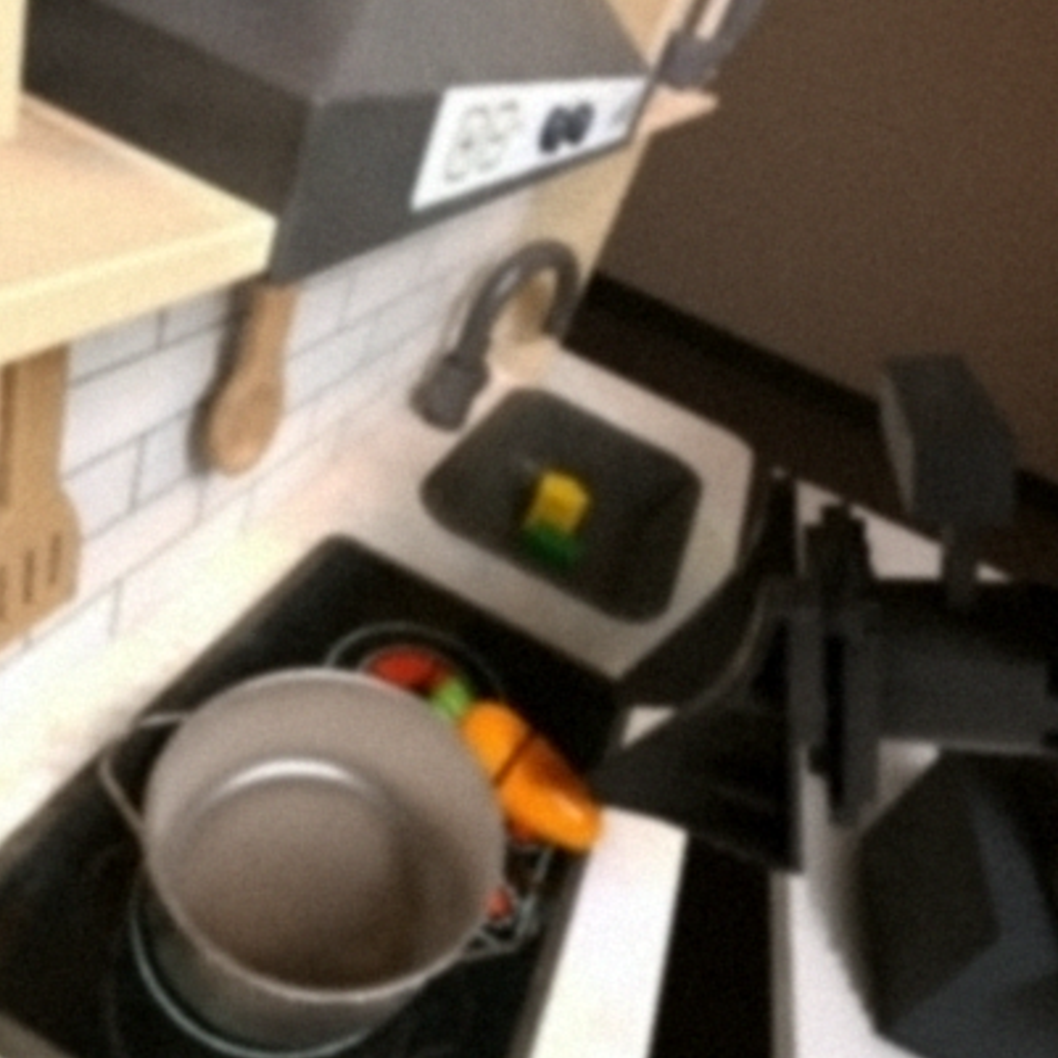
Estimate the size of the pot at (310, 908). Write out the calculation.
Actual size: about 12.1 cm
Edges: (145, 916), (493, 786)
Size in the image = sqrt((493 - 145)^2 + (916 - 786)^2) = 371 px
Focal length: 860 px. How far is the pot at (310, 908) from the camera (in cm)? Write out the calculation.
Depth = focal length * actual size / size in the image = 860 * 12.1 / 371 = 28.0 cm
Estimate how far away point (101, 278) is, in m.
0.095
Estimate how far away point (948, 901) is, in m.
0.482
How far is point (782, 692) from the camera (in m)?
0.267
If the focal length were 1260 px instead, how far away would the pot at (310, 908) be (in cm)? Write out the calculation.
Depth = focal length * actual size / size in the image = 1260 * 12.1 / 371 = 41.1 cm
